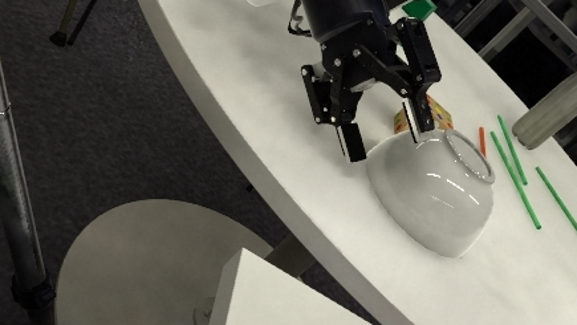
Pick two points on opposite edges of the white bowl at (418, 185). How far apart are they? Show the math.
Real size ≈ 13.7 cm
Edge pixels: (389, 138), (482, 231)
Apparent size = √((482 − 389)² + (231 − 138)²) = 132 px
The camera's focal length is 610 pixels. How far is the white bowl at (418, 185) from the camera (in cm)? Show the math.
Distance from the camera = focal length × real size ÷ apparent size = 610 × 13.7 ÷ 132 = 63.3 cm
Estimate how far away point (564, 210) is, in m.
1.102
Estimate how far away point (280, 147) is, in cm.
54.3
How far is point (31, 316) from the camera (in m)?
0.549
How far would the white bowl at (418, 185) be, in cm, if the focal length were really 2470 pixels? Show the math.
Distance from the camera = focal length × real size ÷ apparent size = 2470 × 13.7 ÷ 132 = 256.4 cm
